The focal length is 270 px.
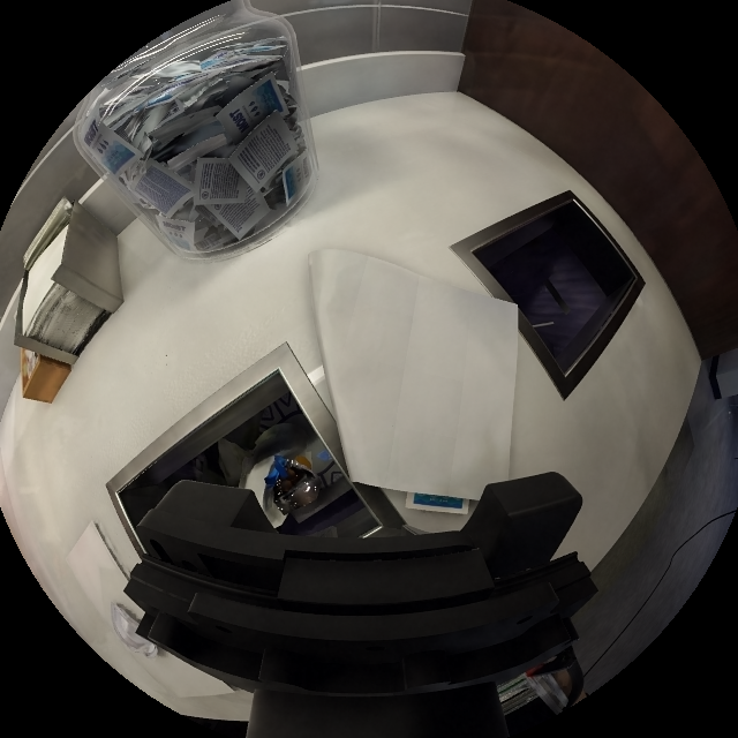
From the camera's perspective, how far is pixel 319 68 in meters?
0.22

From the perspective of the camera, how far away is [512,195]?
0.27m

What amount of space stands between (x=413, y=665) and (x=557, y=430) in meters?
0.25

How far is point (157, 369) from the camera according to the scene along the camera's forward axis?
8.63 inches

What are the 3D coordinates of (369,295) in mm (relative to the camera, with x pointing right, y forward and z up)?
(0, 219, 61)

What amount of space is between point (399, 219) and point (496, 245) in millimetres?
117

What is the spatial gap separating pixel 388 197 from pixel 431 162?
0.10 metres

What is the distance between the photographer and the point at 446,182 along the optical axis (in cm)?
26.7

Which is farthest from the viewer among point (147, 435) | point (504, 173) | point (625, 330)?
point (504, 173)

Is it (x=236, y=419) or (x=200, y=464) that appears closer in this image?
(x=236, y=419)

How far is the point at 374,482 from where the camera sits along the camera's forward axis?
17.7 cm

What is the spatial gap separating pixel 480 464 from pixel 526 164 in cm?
43.3

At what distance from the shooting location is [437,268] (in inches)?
9.39

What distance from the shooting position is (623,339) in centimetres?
22.4

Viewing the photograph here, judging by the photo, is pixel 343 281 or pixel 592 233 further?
pixel 592 233

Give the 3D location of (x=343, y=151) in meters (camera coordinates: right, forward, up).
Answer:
(-0.035, 0.282, 0.292)

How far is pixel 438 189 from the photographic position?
0.26 metres
